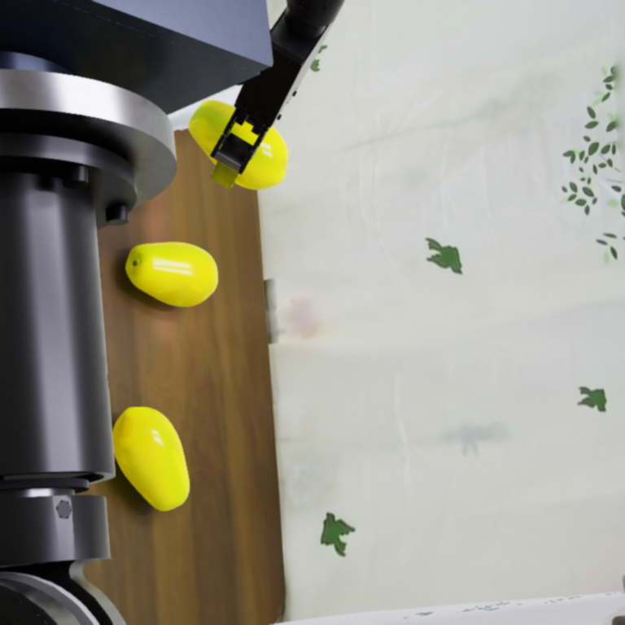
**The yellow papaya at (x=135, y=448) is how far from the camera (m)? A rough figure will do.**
~1.2 m

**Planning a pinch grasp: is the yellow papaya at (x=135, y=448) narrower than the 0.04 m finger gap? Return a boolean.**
False

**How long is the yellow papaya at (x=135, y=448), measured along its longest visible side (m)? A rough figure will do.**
~0.1 m

